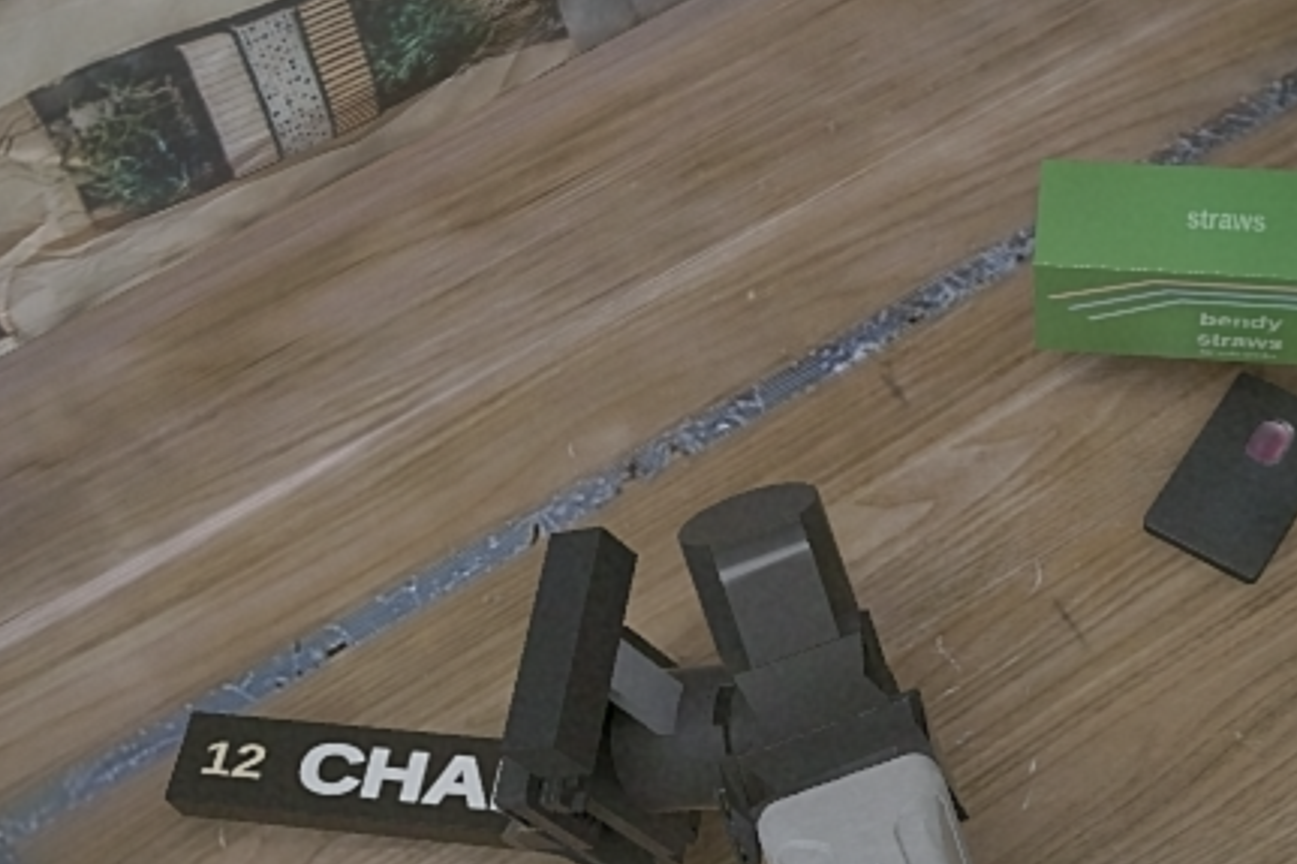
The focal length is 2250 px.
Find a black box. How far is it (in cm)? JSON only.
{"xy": [329, 766], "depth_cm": 101.5}
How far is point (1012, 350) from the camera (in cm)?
115.8
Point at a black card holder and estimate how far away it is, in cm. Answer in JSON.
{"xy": [1286, 441], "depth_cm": 109.6}
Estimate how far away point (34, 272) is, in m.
1.224
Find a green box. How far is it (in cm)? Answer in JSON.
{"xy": [1169, 281], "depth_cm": 99.7}
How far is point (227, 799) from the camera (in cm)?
101.4
